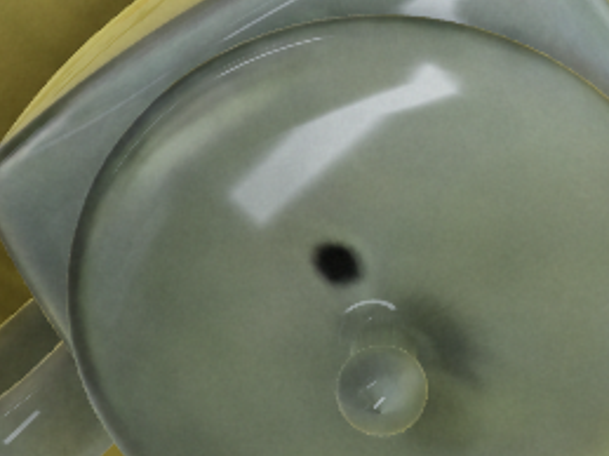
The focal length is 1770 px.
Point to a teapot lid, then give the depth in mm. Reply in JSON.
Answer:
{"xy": [306, 344], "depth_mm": 155}

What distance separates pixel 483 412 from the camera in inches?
6.20

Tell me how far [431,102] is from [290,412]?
32mm

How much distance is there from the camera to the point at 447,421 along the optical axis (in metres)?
0.16

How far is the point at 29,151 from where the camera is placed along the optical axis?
162 millimetres

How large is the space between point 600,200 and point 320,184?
0.078ft

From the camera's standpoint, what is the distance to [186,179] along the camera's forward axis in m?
0.15

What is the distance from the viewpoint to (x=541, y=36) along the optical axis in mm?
152

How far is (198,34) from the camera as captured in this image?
0.508 ft

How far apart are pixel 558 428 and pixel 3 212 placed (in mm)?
54

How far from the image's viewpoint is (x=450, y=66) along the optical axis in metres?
0.15

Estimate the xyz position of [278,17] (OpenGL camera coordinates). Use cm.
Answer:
(-0.2, 1.8, -15.3)

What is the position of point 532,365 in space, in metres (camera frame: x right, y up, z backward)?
(0.020, -0.012, -0.155)

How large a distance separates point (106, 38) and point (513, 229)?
0.05 metres

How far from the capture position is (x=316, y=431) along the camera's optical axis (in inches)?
6.28
